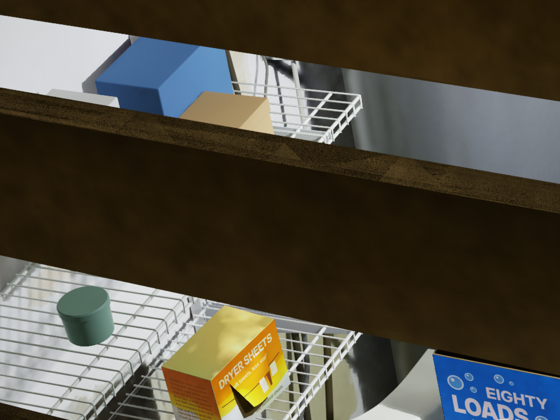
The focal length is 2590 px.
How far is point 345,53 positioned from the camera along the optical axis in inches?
106.17

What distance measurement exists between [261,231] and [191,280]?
0.118 metres

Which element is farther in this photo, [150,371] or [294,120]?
[294,120]

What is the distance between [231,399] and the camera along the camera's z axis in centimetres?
411.1

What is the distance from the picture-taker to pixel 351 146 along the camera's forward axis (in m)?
4.957

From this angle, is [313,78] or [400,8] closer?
[400,8]

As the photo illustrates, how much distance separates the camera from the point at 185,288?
94.42 inches

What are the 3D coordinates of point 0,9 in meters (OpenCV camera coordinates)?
(-0.317, -0.227, 2.937)

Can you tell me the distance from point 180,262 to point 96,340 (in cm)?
138.1

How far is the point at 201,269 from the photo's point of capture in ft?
7.782

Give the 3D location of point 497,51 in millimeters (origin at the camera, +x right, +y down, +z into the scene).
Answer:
(217, -158, 2587)

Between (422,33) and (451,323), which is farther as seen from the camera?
(422,33)

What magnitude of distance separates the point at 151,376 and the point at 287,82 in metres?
0.631

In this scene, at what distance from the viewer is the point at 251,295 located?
92.75 inches

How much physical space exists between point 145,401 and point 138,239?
2052 millimetres

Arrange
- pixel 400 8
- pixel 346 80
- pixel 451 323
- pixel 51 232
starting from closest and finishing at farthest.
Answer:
1. pixel 451 323
2. pixel 51 232
3. pixel 400 8
4. pixel 346 80

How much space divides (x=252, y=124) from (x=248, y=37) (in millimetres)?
1308

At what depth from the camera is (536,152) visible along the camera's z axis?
4.535m

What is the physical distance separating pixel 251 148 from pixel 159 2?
527 millimetres

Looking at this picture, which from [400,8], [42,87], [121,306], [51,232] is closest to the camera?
[51,232]

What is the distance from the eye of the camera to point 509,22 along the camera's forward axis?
2.559 metres

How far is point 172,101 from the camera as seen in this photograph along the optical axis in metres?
4.081

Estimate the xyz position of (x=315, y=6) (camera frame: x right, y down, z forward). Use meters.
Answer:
(0.037, -0.211, 2.682)
